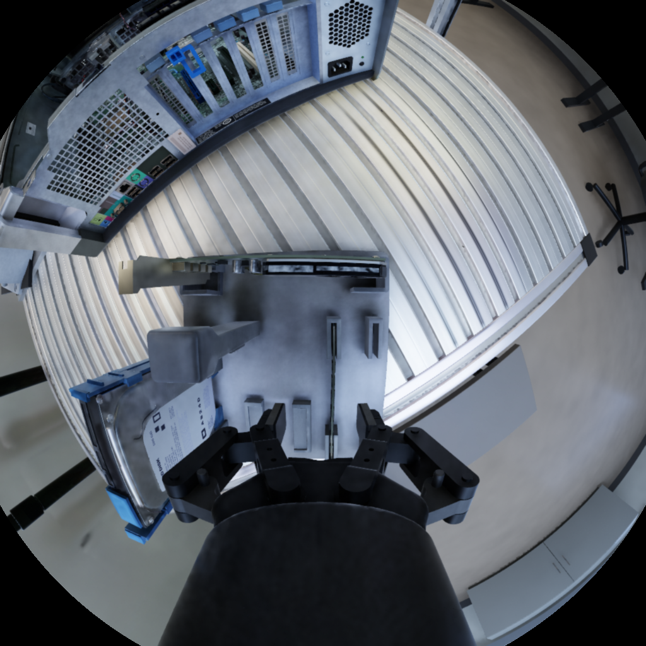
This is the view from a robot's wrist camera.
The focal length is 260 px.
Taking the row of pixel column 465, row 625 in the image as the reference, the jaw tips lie above it.
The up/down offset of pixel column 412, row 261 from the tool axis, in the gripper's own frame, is 12.2 centimeters up.
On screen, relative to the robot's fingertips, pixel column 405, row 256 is higher.
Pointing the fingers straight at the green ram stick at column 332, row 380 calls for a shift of 1.0 centimeters to the right and 1.6 centimeters up.
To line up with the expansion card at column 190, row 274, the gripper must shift left.
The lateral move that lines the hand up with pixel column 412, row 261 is 9.0 centimeters to the right.
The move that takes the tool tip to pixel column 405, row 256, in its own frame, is 8.2 centimeters to the right, 12.7 centimeters up and 7.3 centimeters forward.
